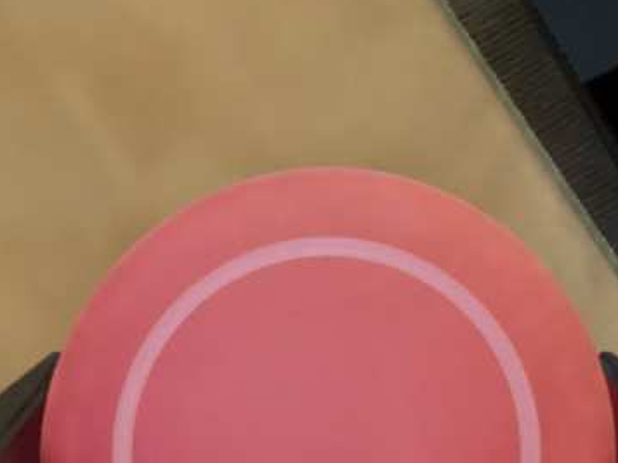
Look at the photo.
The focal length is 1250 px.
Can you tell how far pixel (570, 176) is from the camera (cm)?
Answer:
Approximately 98.3 centimetres
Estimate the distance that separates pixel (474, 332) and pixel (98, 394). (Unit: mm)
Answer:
Approximately 37 millimetres
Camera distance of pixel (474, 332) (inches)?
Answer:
Approximately 4.7 inches
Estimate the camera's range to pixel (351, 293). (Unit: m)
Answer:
Approximately 0.121 metres
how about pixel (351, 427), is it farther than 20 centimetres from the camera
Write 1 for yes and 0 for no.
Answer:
0
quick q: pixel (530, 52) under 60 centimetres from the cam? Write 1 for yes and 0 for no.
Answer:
0
